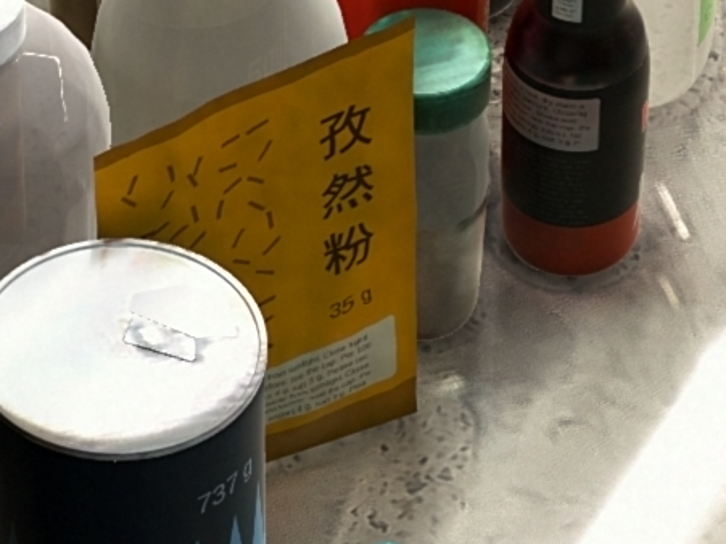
### Are the camera and the dark sauce bottle at (x=559, y=185) separated by more than 1.2 meters?
[A] No
[B] Yes
[B] Yes

### please estimate depth for pixel (x=287, y=477)
[A] 1.13 meters
[B] 1.95 meters
[B] 1.95 meters

### dist the dark sauce bottle at (x=559, y=185) to pixel (x=269, y=203)?
[A] 0.40 meters
[B] 0.14 meters
[C] 0.24 meters
[B] 0.14 meters

### How far does pixel (x=432, y=440) lie from the point of view of this shot?
[A] 0.61 meters
[B] 0.34 meters
[C] 1.09 meters
[D] 1.96 meters
[D] 1.96 meters

### Camera-to-pixel (x=269, y=203) range?
[A] 2.72 meters
[B] 1.86 meters
[C] 0.88 meters
[D] 1.28 meters
[B] 1.86 meters

### Determine whether pixel (x=548, y=321) is located at a distance greater than 1 meter from the camera.
[A] Yes
[B] No
[A] Yes

